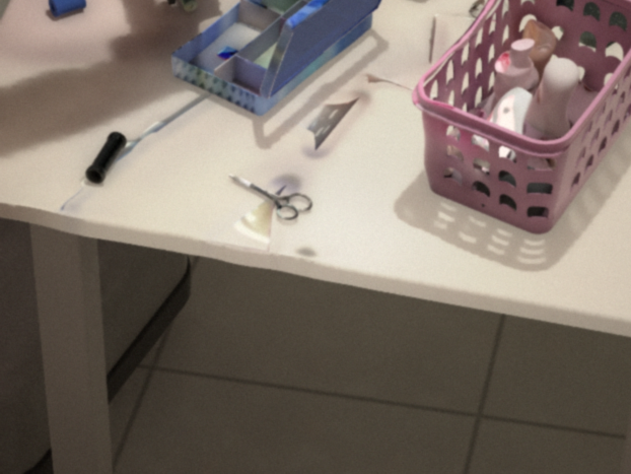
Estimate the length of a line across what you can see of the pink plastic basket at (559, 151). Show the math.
Physical size ≈ 19.3 cm
Edges: (458, 39), (609, 149)
Size in the image = sqrt((609 - 458)^2 + (149 - 39)^2) = 187 px
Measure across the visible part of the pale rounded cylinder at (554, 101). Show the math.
Physical size ≈ 8.0 cm
Edges: (544, 133), (569, 59)
Size in the image = sqrt((569 - 544)^2 + (133 - 59)^2) = 78 px
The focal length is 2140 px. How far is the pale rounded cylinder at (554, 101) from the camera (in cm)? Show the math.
Depth = focal length * physical size / size in the image = 2140 * 8.0 / 78 = 219.5 cm
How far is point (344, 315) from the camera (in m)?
3.050
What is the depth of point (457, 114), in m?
2.008
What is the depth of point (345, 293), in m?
3.082
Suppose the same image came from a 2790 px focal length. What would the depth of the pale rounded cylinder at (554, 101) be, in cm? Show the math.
Depth = focal length * physical size / size in the image = 2790 * 8.0 / 78 = 286.2 cm
